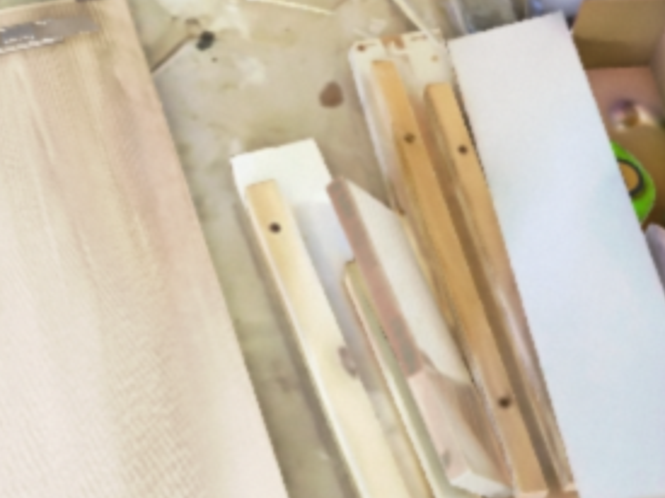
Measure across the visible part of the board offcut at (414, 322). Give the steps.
Real span: about 23.7 cm
Opposite edges: (356, 186), (489, 497)
Apparent span = sqrt((489 - 356)^2 + (497 - 186)^2) = 338 px
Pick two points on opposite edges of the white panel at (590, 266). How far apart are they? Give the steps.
Real span: about 9.5 cm
Opposite edges: (518, 288), (647, 249)
Apparent span = sqrt((647 - 518)^2 + (288 - 249)^2) = 135 px
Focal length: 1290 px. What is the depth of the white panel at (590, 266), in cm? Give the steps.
Depth = focal length * real span / apparent span = 1290 * 9.5 / 135 = 90.8 cm
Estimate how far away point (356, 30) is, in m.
1.062
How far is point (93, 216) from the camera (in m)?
0.925
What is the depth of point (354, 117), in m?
1.018
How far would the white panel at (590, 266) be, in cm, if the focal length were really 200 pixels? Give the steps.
Depth = focal length * real span / apparent span = 200 * 9.5 / 135 = 14.1 cm
